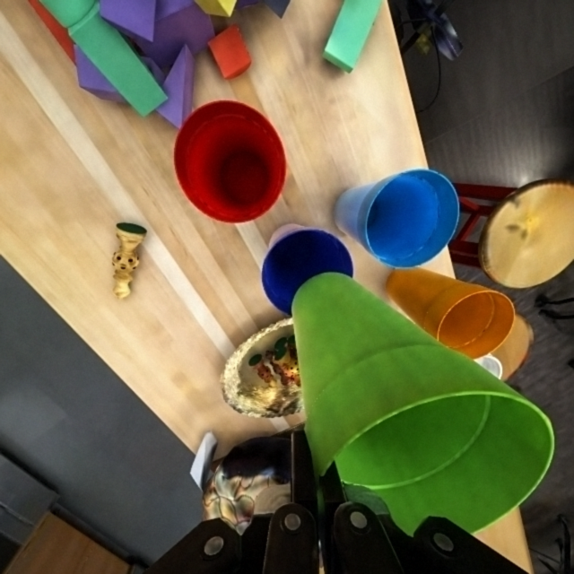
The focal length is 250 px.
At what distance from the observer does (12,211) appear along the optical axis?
32.8 cm

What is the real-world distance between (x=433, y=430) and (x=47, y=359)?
199.6 centimetres

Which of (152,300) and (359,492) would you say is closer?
(359,492)

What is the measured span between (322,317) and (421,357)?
64 mm

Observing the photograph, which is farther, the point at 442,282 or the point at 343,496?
the point at 442,282

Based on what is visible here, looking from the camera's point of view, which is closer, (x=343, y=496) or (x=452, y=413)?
(x=343, y=496)

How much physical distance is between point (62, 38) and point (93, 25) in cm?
9.9

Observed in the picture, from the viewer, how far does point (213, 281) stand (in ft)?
1.26

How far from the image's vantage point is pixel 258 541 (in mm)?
63

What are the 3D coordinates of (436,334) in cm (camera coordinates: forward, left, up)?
(27.4, -16.5, -5.2)

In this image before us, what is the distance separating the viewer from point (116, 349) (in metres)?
0.41

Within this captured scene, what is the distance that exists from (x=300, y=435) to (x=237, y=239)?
30.4 cm

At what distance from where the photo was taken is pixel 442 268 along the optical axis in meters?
0.41

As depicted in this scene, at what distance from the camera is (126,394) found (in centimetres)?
156.8

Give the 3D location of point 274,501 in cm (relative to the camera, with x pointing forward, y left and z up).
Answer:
(7.4, 0.4, -6.4)

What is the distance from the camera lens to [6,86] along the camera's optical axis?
28.4cm

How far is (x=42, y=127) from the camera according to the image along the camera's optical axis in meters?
0.30
